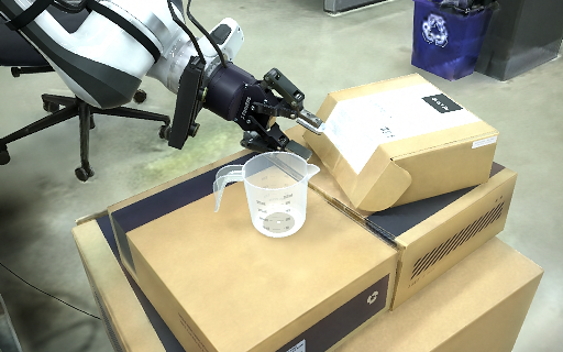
Comparing the small brown cardboard box @ (396,152) and the office chair @ (73,109), the more distant object is the office chair.
Relative to the camera, the clear plastic measuring cup @ (287,191) sits at a depth of 570 mm.
The office chair @ (73,109) lies at a distance from the clear plastic measuring cup @ (287,191) of about 1786 mm.
Seen from the camera, of the spot at pixel (77,177) and the spot at pixel (408,177) the further one is the spot at pixel (77,177).
As far as I can tell, the spot at pixel (195,325) is 524 mm from the camera.
Seen from the camera, the spot at pixel (553,229) lies at a depth of 1677 mm.
Measured from the camera, the farther of the spot at pixel (357,235) and the spot at pixel (508,231) is the spot at pixel (508,231).
The spot at pixel (111,54) sits 590 mm from the camera.
